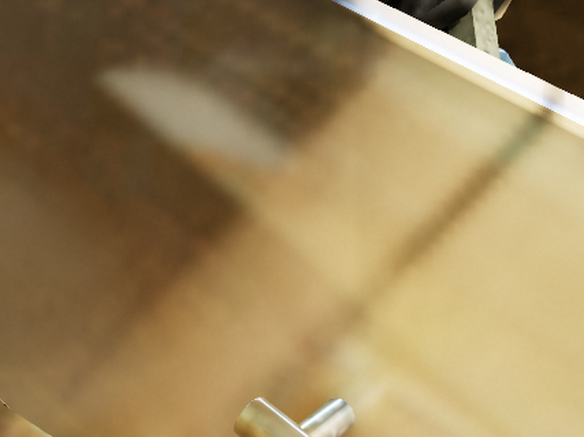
Operator: At what distance from the camera does the point at x=534, y=120 appear (centimeters)?
Robot: Roughly 19 centimeters
Operator: How much further from the camera does the point at x=86, y=145 appear to be than the point at x=473, y=134 (centimeters)?
Robot: Roughly 8 centimeters
Operator: Between the point at x=8, y=160 and the point at x=395, y=112, what's closest to the camera?
Robot: The point at x=395, y=112
Operator: How far away from the viewer does the point at x=107, y=383 sit (centimeters)?
Robot: Roughly 31 centimeters
Operator: what is distance of the point at x=580, y=419 to the camera
I need it in centimeters.
Robot: Roughly 21 centimeters
